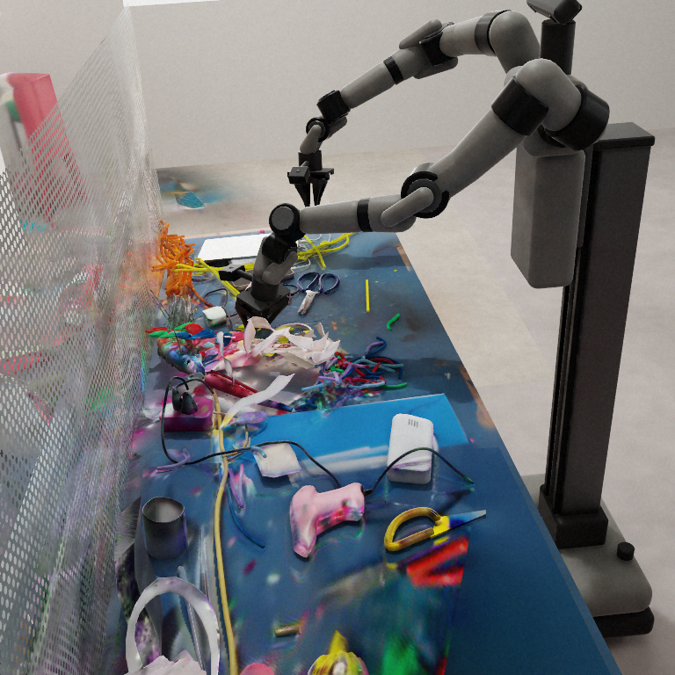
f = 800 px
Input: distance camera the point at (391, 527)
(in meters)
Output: 1.15 metres.
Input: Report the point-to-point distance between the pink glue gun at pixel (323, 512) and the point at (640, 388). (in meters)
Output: 2.07 metres.
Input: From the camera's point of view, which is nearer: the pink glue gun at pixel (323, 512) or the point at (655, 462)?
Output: The pink glue gun at pixel (323, 512).
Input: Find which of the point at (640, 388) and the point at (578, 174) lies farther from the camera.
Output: The point at (640, 388).
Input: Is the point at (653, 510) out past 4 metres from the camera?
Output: No.
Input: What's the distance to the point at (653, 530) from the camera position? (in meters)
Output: 2.30 metres.
